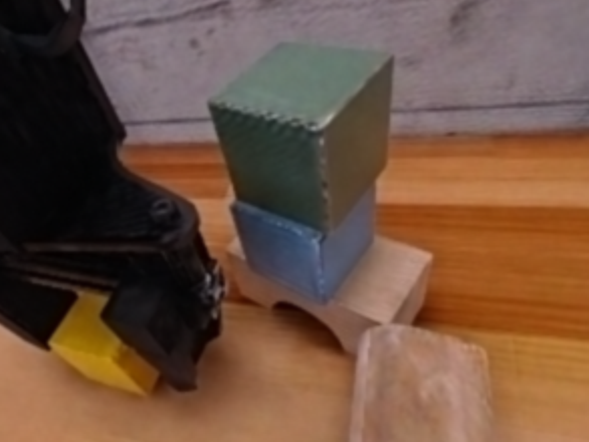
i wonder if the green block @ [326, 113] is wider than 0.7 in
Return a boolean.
true

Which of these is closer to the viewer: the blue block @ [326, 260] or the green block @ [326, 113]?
the green block

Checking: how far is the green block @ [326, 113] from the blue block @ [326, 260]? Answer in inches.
about 1.6 in

